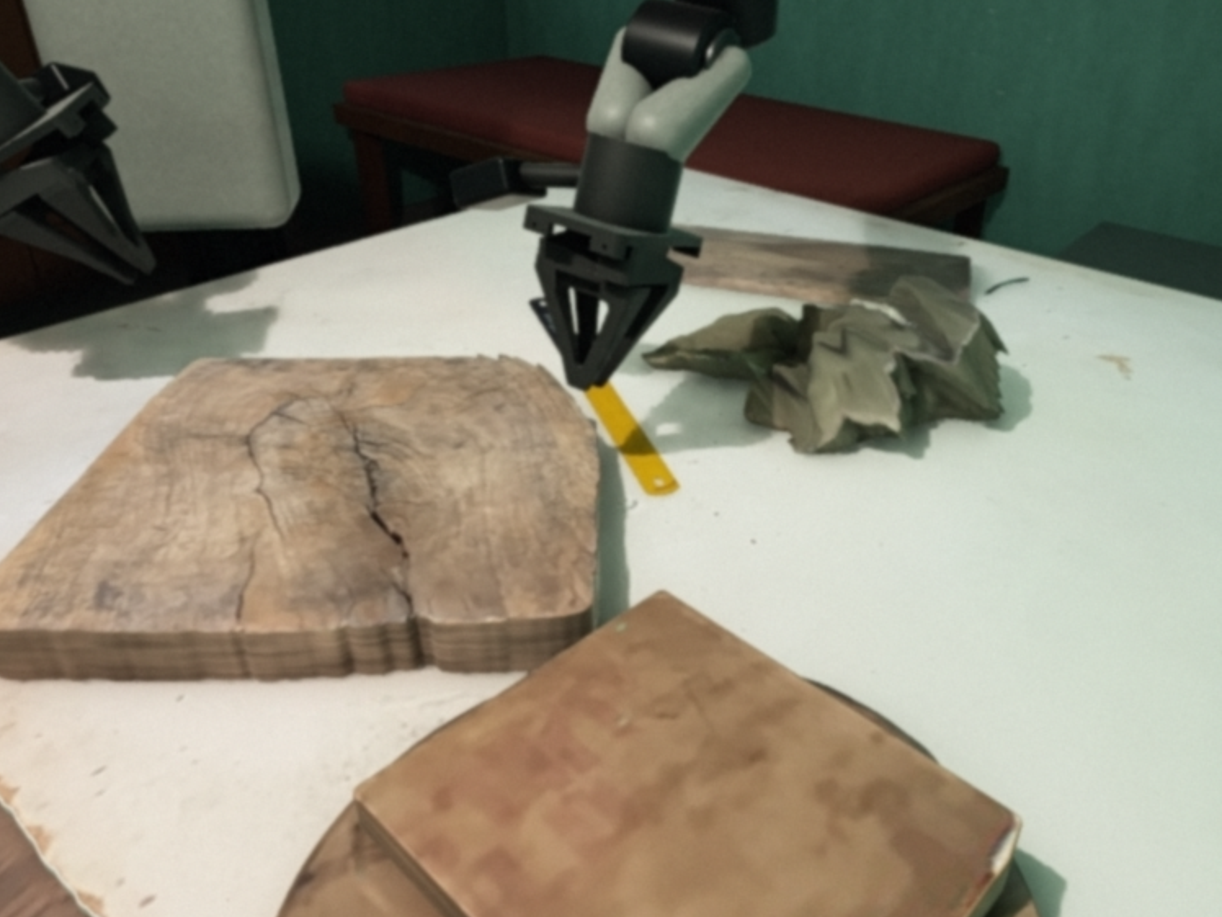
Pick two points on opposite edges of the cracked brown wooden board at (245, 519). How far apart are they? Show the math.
Physical size ≈ 28.4 cm
Opposite edges: (35, 523), (601, 513)
Size in pixels = √((601 - 35)² + (523 - 513)²) = 566 px
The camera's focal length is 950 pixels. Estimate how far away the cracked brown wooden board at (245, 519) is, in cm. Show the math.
Distance = focal length × physical size / size in pixels = 950 × 28.4 / 566 = 47.7 cm
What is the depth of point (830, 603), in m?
0.507
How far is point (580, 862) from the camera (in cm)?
32.1
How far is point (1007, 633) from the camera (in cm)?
49.3
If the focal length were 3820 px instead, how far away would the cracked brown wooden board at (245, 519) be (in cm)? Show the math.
Distance = focal length × physical size / size in pixels = 3820 × 28.4 / 566 = 191.7 cm
